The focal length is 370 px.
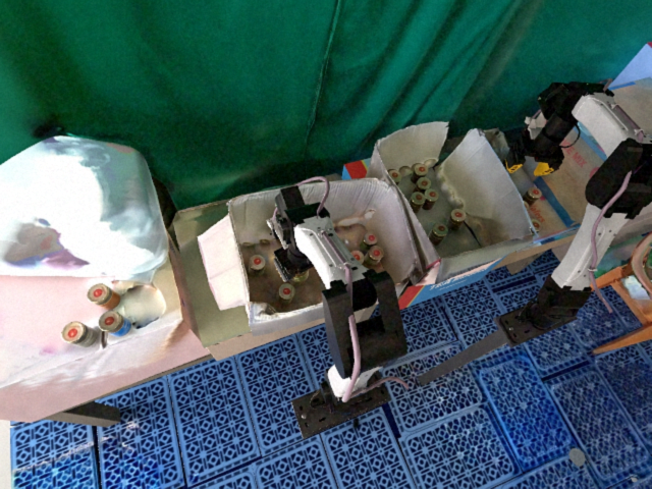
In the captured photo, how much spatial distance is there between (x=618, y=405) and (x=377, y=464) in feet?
4.026

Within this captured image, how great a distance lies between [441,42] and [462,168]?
39.0 centimetres

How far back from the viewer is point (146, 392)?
164.3 centimetres

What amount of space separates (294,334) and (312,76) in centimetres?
122.9

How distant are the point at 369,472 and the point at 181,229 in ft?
4.145

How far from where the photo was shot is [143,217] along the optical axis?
886 mm

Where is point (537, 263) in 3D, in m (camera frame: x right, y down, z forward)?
(1.232, 0.110, 2.144)

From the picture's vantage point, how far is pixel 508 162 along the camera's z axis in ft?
3.299

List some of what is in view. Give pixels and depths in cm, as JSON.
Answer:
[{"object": "lidded container", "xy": [75, 337], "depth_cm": 82.5}, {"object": "large white plastic bag", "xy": [77, 199], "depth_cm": 83.6}]

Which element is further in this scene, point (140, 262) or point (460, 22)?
point (460, 22)

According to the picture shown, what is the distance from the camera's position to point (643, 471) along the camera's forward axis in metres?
1.653

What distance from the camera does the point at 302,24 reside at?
866 millimetres

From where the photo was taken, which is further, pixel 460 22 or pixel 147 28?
pixel 460 22

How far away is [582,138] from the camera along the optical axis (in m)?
1.191

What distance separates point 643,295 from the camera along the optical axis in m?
1.618

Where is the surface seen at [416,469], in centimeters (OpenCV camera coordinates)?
(38.8, 96.6, 158.1)

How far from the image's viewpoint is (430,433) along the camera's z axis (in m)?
1.654

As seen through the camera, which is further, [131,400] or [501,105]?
[131,400]
